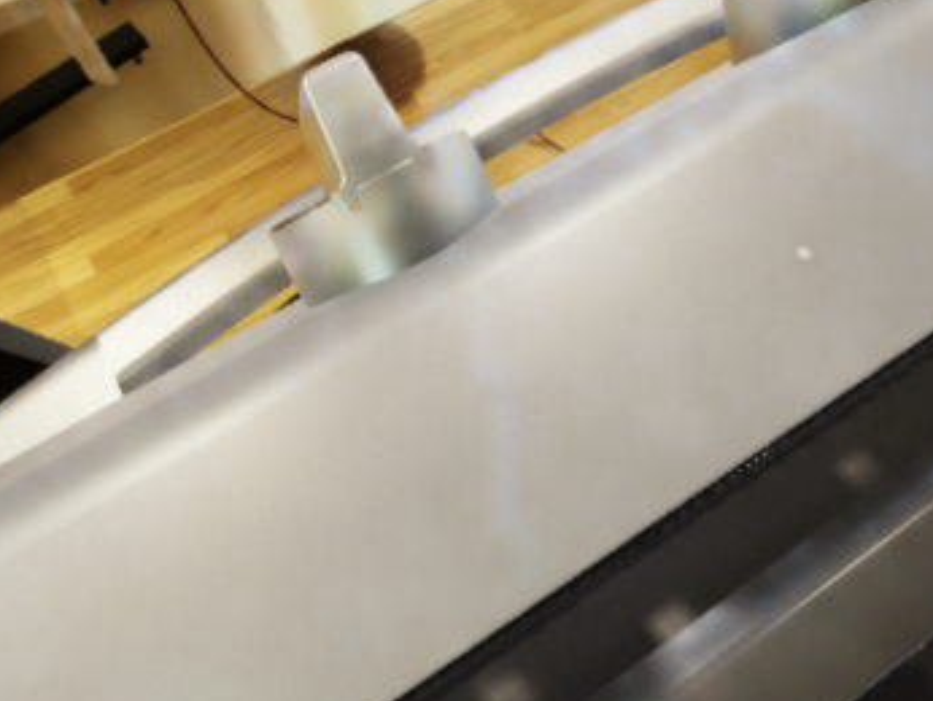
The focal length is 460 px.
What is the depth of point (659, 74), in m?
1.21
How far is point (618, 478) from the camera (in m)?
0.06
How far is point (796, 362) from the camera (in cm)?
6.7
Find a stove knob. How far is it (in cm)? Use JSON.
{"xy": [330, 241], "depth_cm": 7.7}
